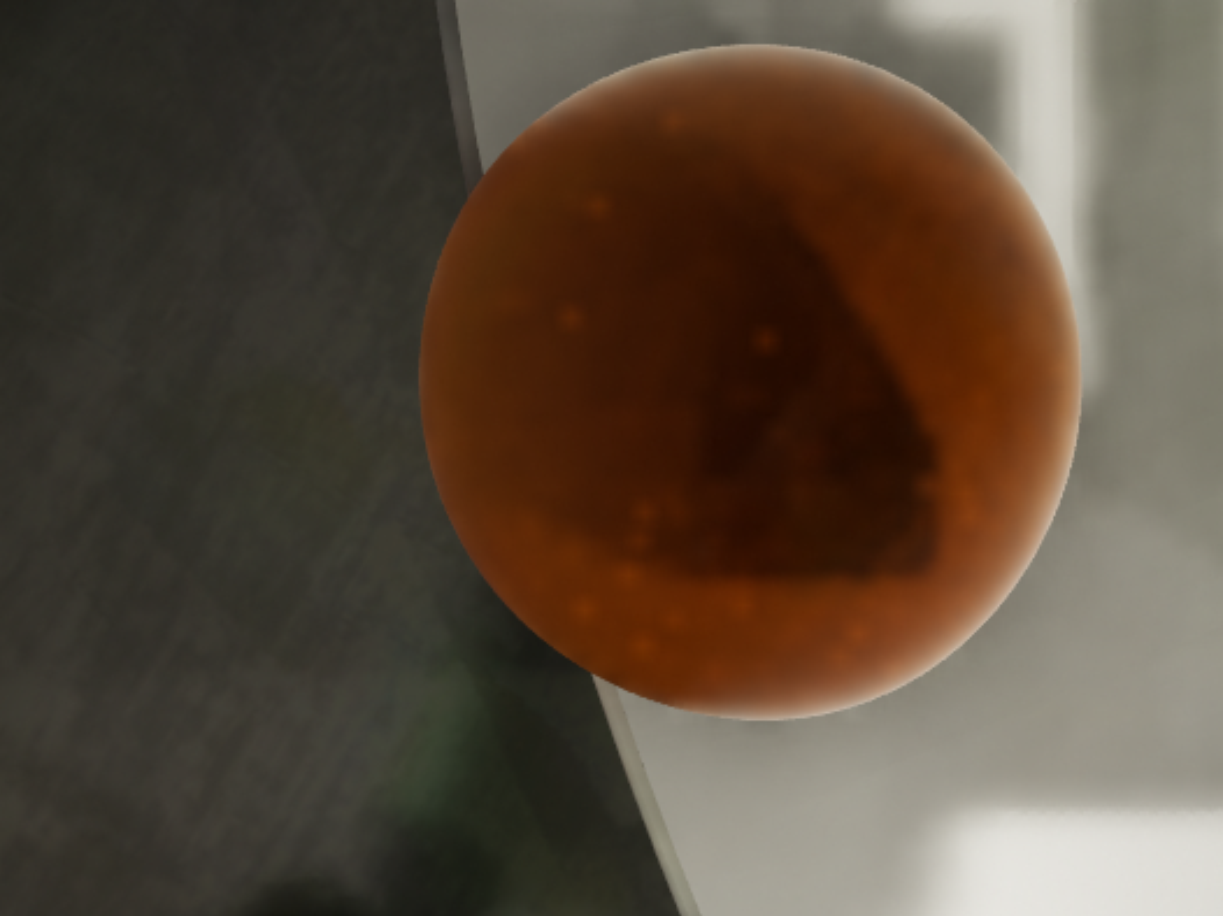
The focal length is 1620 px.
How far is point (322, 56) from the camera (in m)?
0.948
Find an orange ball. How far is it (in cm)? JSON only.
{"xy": [807, 366], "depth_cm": 14.2}
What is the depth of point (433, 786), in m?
0.938
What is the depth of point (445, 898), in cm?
93.7
